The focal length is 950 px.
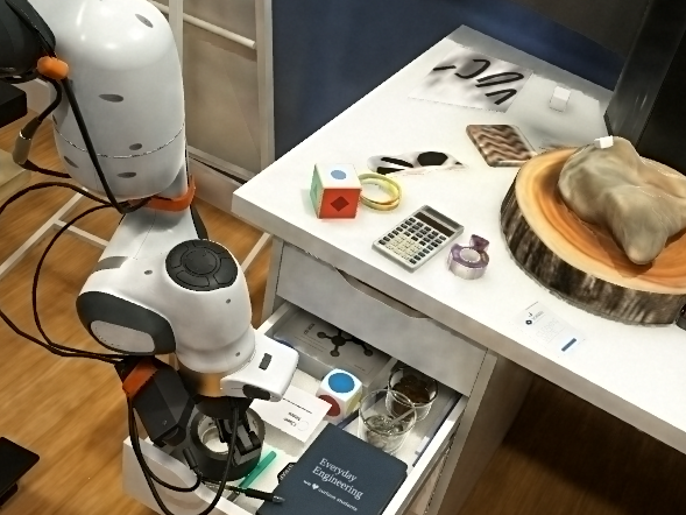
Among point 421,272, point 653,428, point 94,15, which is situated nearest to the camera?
point 94,15

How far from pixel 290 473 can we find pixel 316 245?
307 mm

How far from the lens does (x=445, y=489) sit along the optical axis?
144.3 centimetres

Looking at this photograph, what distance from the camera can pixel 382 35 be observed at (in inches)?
77.98

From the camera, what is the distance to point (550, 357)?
3.878 ft

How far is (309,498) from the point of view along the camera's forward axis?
1233 mm

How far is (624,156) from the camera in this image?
4.347 ft

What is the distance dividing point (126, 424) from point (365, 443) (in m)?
0.777

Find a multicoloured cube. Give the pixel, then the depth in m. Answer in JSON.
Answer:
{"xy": [340, 199], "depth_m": 1.299}

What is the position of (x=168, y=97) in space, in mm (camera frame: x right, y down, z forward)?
(-144, -133, 805)

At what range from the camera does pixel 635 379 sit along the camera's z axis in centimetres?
117.7

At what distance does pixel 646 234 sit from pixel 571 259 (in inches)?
4.11

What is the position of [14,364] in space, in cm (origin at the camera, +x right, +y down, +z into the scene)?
(-67.0, 21.9, 200.8)

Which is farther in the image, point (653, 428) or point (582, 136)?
point (582, 136)

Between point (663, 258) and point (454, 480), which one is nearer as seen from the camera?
point (663, 258)

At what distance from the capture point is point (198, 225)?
1086mm

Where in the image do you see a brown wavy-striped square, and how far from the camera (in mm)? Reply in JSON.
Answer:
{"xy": [504, 152], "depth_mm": 1505}

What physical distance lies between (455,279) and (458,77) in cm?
54.9

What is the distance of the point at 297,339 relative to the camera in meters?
1.428
